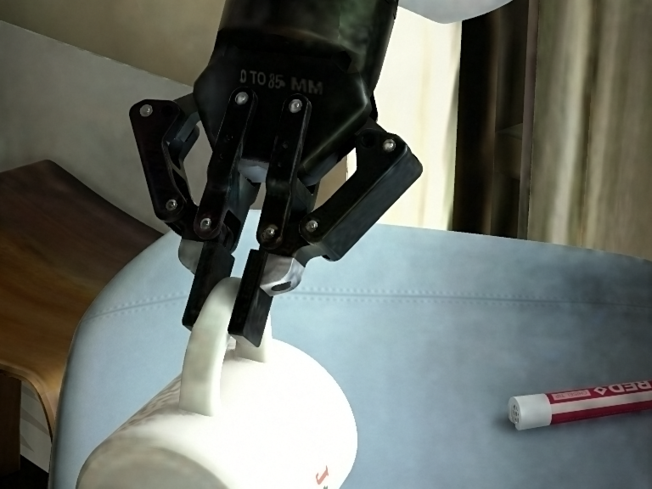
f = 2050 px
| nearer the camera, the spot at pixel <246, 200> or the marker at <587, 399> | spot at pixel <246, 200> |
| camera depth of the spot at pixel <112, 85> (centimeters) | 196.8 |
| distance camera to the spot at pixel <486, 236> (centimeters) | 123.5 |
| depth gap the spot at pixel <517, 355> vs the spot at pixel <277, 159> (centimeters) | 28.0 |
